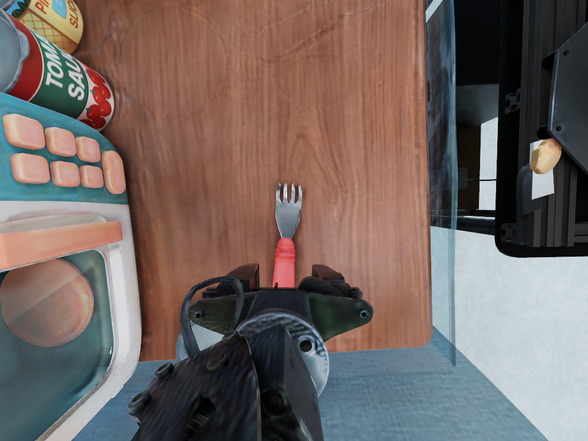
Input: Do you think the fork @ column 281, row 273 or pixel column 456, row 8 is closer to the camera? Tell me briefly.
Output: That would be the fork @ column 281, row 273.
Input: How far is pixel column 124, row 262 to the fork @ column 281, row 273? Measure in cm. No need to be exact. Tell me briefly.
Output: Close to 14 cm.
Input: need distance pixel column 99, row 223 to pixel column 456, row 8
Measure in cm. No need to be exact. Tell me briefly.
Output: They're about 63 cm apart.
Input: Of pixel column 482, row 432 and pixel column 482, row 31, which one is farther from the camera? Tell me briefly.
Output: Probably pixel column 482, row 31.
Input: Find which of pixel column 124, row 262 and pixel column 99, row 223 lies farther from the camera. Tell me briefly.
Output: Farther: pixel column 124, row 262
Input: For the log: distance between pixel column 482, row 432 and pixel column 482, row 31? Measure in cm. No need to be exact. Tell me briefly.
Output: ~61 cm
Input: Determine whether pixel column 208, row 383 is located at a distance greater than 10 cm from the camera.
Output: no
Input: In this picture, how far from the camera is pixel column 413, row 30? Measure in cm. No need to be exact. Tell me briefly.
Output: It's about 24 cm away.
